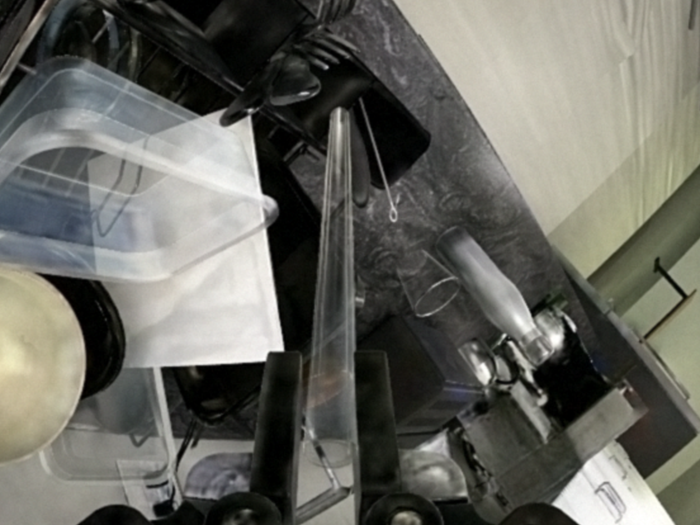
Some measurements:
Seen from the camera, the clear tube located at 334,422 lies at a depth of 8.6 cm.
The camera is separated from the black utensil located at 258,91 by 19.6 cm.
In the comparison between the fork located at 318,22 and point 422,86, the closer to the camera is the fork located at 318,22.
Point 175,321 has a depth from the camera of 36.1 cm.
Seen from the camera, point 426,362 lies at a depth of 87.1 cm.
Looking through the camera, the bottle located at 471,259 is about 77.4 cm away.
